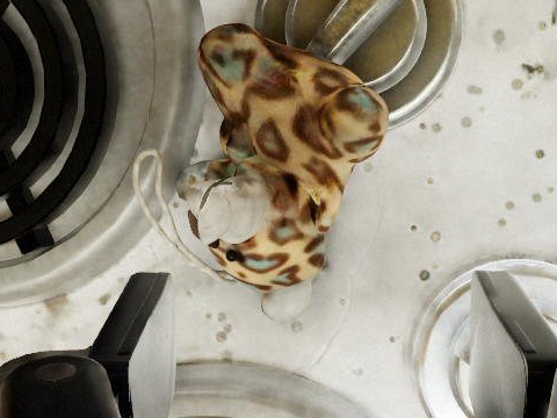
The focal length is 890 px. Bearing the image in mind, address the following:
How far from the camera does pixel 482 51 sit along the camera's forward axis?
0.224m

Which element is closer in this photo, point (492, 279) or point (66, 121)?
point (492, 279)

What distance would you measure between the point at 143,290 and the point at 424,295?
114 millimetres

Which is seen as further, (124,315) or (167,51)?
(167,51)

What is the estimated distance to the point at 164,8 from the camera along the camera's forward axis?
230 mm

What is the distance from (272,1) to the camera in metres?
0.229

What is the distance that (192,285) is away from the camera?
244 mm

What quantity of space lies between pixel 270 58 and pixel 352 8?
0.023 meters

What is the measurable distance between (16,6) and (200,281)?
86mm

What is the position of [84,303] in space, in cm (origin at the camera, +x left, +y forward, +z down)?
(5.4, 25.1, 2.6)

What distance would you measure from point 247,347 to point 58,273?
0.055m

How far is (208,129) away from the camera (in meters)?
0.241

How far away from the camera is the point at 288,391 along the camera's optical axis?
23.1cm

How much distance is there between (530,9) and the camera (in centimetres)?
22.1

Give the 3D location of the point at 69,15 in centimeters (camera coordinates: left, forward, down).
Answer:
(5.6, 24.2, -5.2)

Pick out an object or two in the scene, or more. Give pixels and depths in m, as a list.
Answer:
- plush toy (325, 125): 0.193 m

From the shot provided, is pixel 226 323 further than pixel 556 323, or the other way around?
pixel 226 323

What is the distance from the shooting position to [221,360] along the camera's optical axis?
24.3 cm
